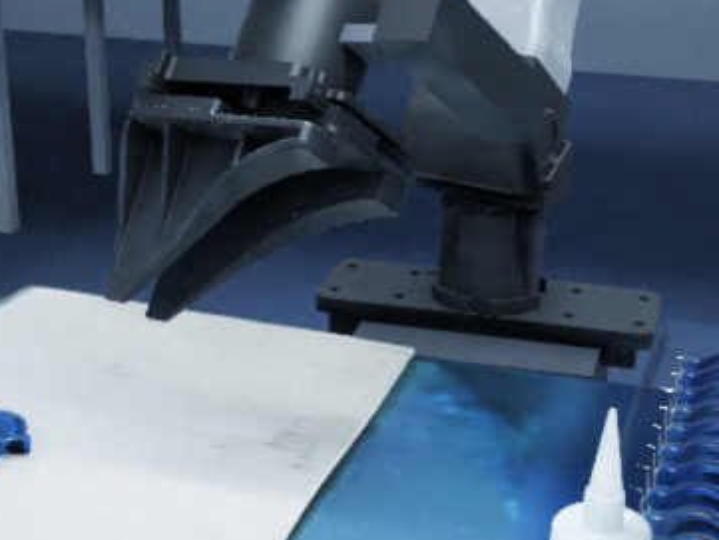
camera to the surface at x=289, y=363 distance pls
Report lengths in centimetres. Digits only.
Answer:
70.6
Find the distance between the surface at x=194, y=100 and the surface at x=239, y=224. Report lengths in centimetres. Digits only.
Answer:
6.2
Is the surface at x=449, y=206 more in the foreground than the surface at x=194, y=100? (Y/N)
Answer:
N
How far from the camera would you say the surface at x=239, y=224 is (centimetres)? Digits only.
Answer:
57.3
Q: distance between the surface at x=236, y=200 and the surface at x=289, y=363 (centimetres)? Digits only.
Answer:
18.8
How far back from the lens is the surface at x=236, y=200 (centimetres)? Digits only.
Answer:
53.6
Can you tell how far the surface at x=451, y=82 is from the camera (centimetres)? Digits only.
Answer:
50.4
